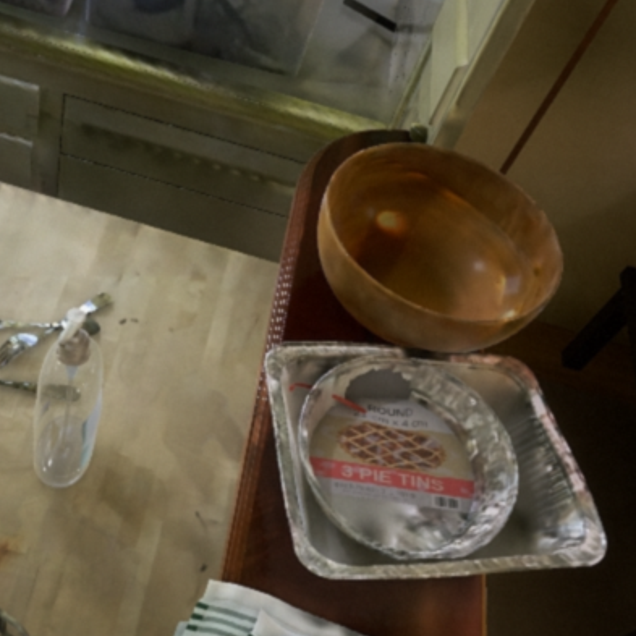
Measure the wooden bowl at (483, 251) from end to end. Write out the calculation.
Actual size ≈ 28.5 cm
Opposite edges: (317, 225), (561, 274)
Size in the image = √((561 - 317)² + (274 - 225)²) = 249 px
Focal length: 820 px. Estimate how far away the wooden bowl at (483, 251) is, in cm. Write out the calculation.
Depth = focal length × actual size / size in the image = 820 × 28.5 / 249 = 93.9 cm
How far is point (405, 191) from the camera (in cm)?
103.3
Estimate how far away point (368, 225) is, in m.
1.031
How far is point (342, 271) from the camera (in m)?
0.876
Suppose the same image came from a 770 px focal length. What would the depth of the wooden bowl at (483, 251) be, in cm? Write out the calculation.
Depth = focal length × actual size / size in the image = 770 × 28.5 / 249 = 88.1 cm
